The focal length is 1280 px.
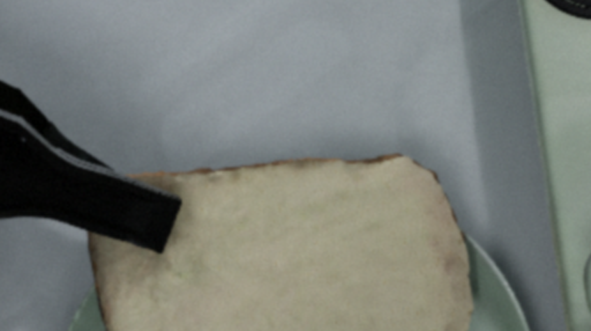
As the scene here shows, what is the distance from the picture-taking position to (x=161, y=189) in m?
0.450

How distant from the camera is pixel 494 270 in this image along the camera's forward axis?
1.520 feet

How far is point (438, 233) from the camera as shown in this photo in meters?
0.455

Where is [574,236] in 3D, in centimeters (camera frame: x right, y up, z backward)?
(9.3, -2.4, -42.7)

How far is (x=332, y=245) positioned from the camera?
0.455 metres

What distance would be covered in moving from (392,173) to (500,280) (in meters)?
0.056

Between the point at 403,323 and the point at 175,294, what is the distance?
0.082m

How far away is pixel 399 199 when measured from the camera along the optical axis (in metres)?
0.455

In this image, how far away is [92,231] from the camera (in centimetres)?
43.0

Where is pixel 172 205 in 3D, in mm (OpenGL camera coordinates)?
(-42, -14, -438)

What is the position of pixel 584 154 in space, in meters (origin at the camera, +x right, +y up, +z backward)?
(0.099, 0.004, -0.436)

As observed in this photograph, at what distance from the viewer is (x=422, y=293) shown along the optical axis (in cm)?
45.6

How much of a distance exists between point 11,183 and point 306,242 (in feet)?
0.347

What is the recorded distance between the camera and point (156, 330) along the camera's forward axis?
0.454 metres

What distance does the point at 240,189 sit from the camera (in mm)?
457

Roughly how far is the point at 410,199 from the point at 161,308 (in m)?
0.097

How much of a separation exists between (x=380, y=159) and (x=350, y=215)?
0.078 ft

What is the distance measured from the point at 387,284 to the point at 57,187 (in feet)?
0.397
